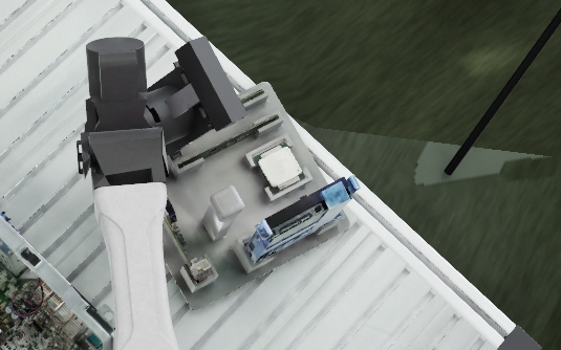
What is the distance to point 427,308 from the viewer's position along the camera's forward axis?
132.6cm

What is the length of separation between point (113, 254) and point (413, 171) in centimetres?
135.7

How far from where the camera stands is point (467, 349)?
52.02 inches

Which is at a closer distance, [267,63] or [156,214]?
[156,214]

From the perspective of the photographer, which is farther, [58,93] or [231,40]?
[231,40]

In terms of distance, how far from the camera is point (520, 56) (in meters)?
2.365

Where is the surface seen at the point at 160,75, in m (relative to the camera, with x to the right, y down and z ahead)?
(-0.147, -0.122, 1.345)

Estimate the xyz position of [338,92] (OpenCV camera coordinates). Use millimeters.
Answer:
(119, -170, 2275)

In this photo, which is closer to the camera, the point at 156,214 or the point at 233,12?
the point at 156,214

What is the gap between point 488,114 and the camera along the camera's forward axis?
219.1cm

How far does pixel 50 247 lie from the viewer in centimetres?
128.2

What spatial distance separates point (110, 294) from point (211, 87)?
32.6cm

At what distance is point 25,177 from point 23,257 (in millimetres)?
228

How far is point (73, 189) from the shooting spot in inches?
50.85

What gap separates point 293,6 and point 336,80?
0.183 m

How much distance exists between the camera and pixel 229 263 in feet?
4.240

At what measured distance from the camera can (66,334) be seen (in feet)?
4.019
